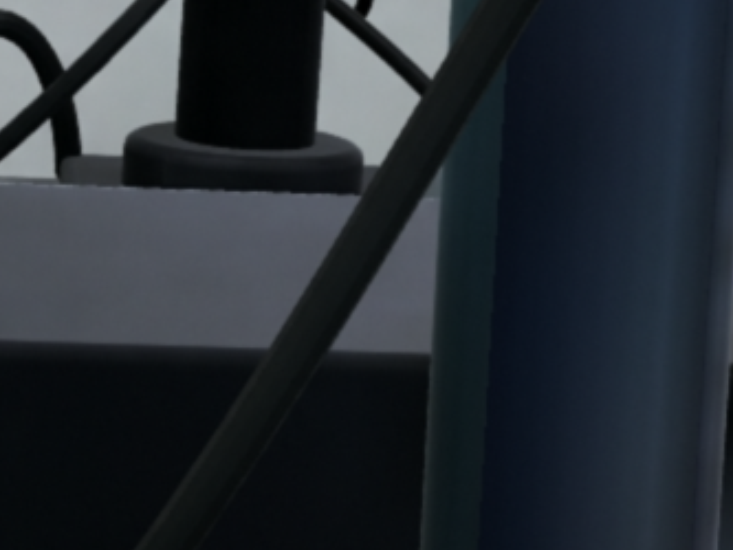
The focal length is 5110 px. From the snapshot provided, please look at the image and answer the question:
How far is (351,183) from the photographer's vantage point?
1.01 metres

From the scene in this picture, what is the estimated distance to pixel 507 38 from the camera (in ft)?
1.44

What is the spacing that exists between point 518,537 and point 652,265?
2.8 cm

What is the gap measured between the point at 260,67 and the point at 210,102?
1.2 cm

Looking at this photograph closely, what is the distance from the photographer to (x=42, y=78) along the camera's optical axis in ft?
3.39

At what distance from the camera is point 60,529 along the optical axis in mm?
640

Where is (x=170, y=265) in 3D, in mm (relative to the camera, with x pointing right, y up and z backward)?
(-27, 1, -693)

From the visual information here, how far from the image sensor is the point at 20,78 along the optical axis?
2090mm

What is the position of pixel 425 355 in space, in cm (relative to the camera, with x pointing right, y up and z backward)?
(0.7, -1.0, -64.2)

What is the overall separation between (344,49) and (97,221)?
4.535ft

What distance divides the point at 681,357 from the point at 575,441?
0.041 ft

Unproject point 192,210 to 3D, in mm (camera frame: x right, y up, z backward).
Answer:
(-25, 9, -738)

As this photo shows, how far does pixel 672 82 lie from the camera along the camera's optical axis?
466 mm

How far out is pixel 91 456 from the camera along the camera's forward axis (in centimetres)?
63.8

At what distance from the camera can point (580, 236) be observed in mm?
467

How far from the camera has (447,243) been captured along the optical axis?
0.48 metres

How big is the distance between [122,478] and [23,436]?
14 mm
